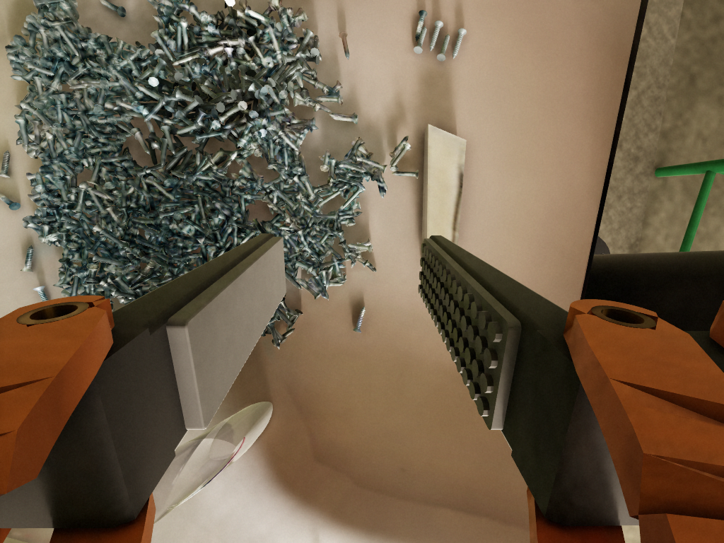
Of the two, the green stool near column 716, row 166 and the point at column 647, row 266, which is closest to the camera? Answer: the point at column 647, row 266
Tell me the distance between the camera and the cream rectangular bar near column 444, row 194. (Unit: centimeters) Answer: about 22.7cm
Compute the depth of the point at column 266, row 78 in camera coordinates. (Unit: centimeters) Answer: about 23.2cm
Tell me the distance between the camera and the point at column 143, row 225. (Unit: centimeters) Answer: about 23.4cm
Find the distance between the green stool near column 716, row 166 and the point at column 266, row 78. (Unit: centimeters) Answer: about 125.9cm
What's the depth to the point at column 443, row 52? (Unit: centimeters) Answer: about 23.7cm
